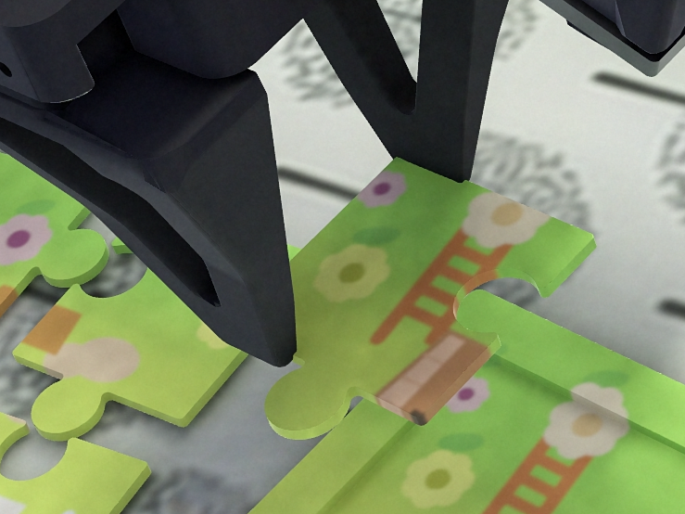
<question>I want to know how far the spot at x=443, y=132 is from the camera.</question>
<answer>~477 mm</answer>
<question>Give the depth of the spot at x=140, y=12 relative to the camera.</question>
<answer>~404 mm</answer>
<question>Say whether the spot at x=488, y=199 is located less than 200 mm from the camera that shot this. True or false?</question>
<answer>False</answer>
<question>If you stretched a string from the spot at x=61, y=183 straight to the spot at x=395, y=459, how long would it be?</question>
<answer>~85 mm</answer>
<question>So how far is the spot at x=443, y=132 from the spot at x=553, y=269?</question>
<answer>~29 mm</answer>
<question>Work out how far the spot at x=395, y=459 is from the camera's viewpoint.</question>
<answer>~505 mm</answer>
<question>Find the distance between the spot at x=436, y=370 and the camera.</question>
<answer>~457 mm</answer>
